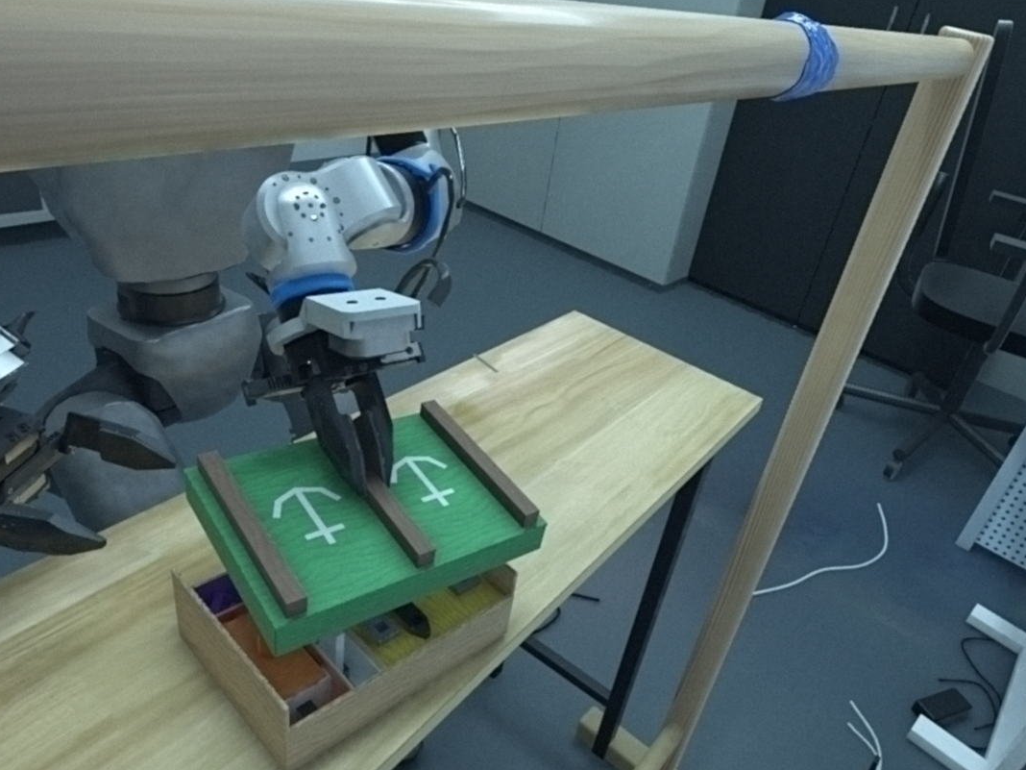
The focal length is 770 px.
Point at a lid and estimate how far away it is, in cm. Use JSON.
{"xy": [446, 521], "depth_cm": 50.2}
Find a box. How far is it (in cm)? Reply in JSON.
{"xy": [319, 728], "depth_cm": 45.3}
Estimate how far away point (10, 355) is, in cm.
45.3
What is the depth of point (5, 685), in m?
0.467
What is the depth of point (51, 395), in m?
1.775
